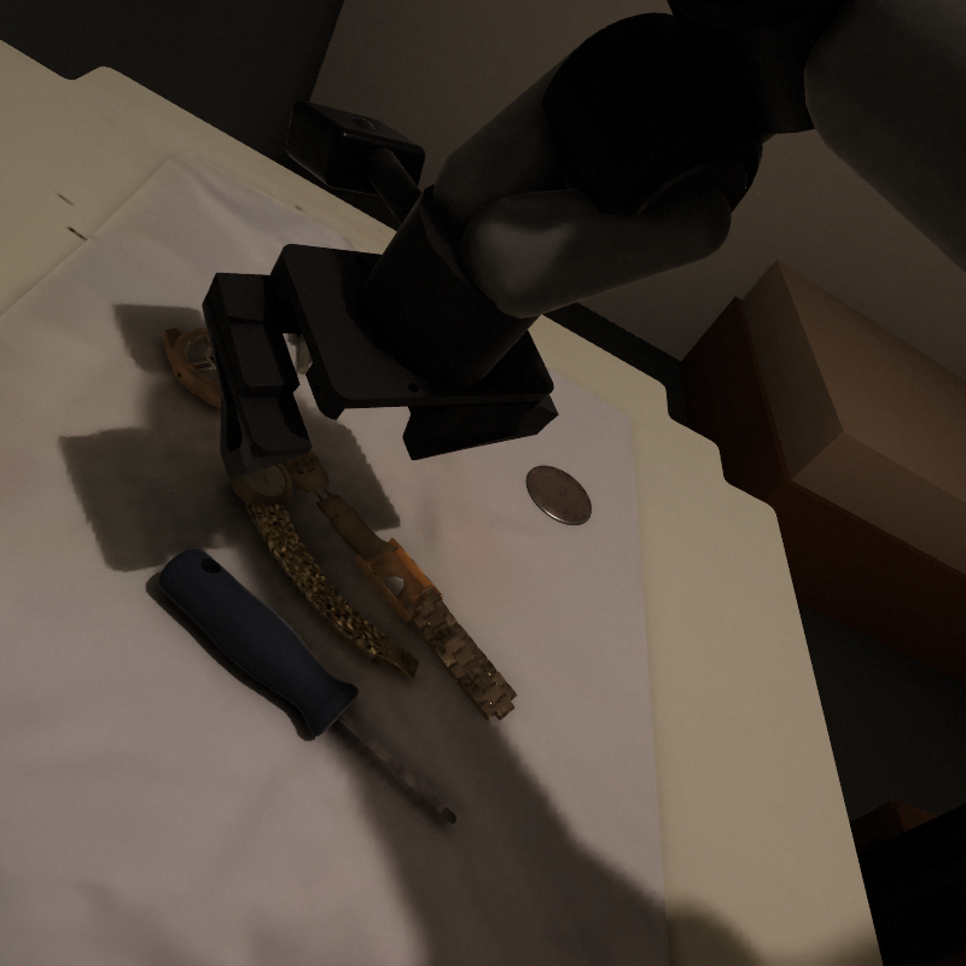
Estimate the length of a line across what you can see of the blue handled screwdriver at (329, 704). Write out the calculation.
Physical size ≈ 16.1 cm
Opposite edges: (170, 560), (456, 819)
Size in the image = √((456 − 170)² + (819 − 560)²) = 386 px
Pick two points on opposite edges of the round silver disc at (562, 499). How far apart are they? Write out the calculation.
Physical size ≈ 5.2 cm
Opposite edges: (531, 468), (585, 522)
Size in the image = √((585 − 531)² + (522 − 468)²) = 76 px
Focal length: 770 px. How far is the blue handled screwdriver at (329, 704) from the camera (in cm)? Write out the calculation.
Depth = focal length × physical size / size in the image = 770 × 16.1 / 386 = 32.1 cm
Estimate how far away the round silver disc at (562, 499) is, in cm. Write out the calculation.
Depth = focal length × physical size / size in the image = 770 × 5.2 / 76 = 52.7 cm
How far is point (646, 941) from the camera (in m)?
0.344
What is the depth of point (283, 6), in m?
1.537
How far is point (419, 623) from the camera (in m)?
0.389
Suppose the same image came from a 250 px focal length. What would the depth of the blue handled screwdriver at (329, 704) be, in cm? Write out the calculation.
Depth = focal length × physical size / size in the image = 250 × 16.1 / 386 = 10.4 cm
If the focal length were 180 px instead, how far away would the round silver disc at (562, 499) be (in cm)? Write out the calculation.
Depth = focal length × physical size / size in the image = 180 × 5.2 / 76 = 12.3 cm
